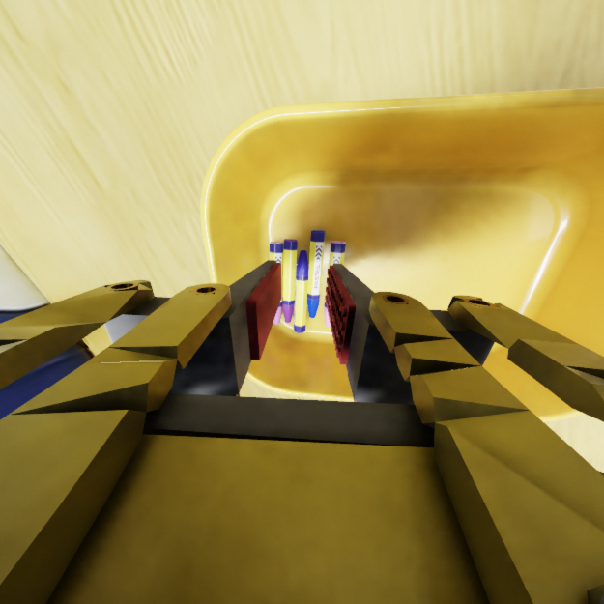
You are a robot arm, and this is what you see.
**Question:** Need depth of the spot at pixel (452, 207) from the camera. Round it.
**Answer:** It's 5 inches away.

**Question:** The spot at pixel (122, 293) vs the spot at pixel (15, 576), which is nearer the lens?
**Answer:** Should be the spot at pixel (15, 576).

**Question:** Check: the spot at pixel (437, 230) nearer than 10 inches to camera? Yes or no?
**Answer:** Yes

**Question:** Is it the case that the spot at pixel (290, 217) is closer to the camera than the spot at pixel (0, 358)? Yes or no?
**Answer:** No

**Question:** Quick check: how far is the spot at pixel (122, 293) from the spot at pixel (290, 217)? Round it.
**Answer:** Best guess: 5 inches.

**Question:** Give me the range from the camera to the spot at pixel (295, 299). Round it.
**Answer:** About 7 inches from the camera.

